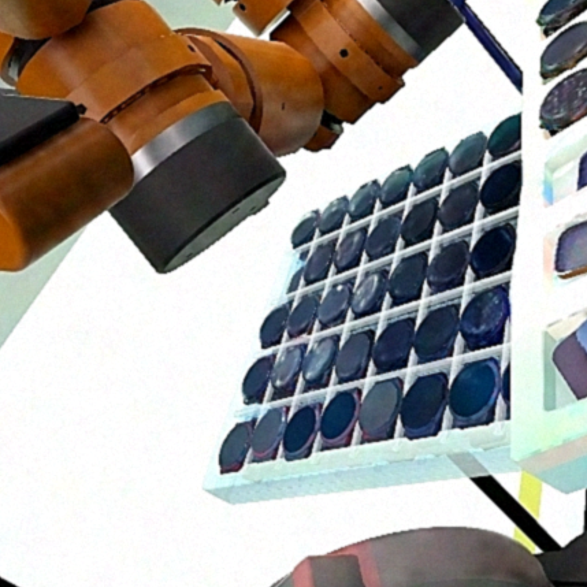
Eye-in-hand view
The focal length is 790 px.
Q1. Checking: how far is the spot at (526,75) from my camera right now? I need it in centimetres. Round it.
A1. 60cm

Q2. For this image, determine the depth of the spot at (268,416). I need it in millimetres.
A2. 857mm

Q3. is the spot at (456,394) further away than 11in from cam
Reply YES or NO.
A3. YES

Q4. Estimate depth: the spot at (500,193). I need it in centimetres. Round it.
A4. 74cm

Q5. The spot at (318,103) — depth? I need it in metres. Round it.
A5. 0.54m

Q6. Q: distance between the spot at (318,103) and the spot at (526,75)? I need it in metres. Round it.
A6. 0.18m

